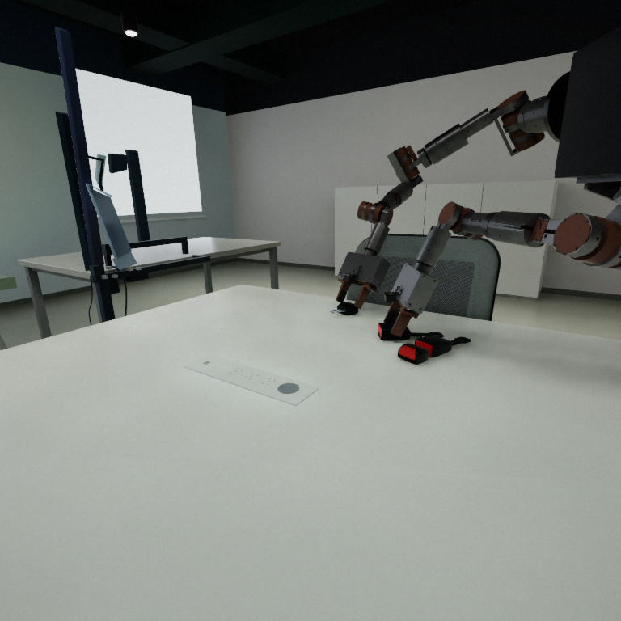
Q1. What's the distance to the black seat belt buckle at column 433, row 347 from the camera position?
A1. 81.1 cm or so.

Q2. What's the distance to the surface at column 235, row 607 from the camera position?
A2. 33.0 cm or so.

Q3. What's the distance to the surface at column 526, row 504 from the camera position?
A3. 43.2 cm or so.

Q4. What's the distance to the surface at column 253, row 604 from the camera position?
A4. 33.3 cm or so.

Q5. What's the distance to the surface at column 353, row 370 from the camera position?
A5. 77.3 cm or so.

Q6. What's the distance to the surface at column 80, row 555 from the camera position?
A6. 38.2 cm or so.

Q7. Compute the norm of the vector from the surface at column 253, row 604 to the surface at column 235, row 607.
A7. It comes to 1.5 cm.

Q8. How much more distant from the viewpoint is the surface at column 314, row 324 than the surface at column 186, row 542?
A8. About 66.2 cm further away.

